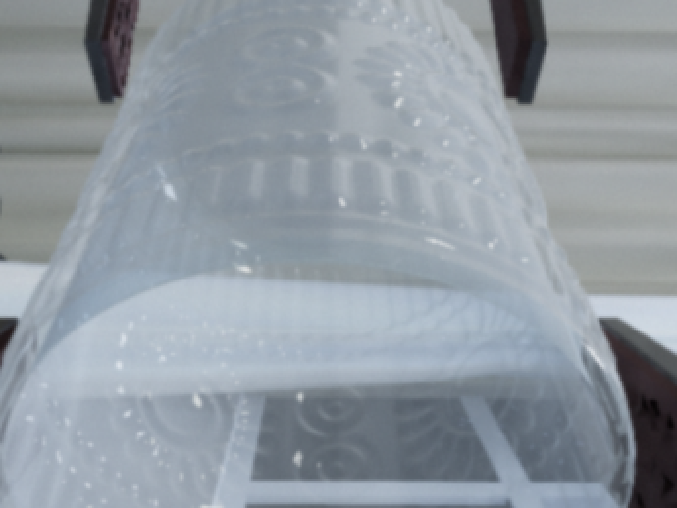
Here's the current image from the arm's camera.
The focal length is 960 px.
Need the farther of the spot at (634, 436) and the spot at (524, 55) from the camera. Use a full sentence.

From the camera's viewpoint, the farther of the spot at (634, 436) and the spot at (524, 55) is the spot at (524, 55).

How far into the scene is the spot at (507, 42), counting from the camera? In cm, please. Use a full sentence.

The distance from the camera to the spot at (507, 42) is 23.4 centimeters.

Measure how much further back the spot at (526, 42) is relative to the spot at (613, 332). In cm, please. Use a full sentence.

Seen from the camera, the spot at (526, 42) lies further off than the spot at (613, 332) by about 9.0 centimeters.

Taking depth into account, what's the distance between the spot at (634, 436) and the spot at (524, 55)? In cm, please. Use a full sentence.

The vector from the spot at (634, 436) to the spot at (524, 55) has a length of 12.9 centimeters.

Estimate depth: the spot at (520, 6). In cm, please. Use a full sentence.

The spot at (520, 6) is at a depth of 22.8 centimeters.

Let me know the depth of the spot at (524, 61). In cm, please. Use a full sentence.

The range from the camera to the spot at (524, 61) is 22.6 centimeters.

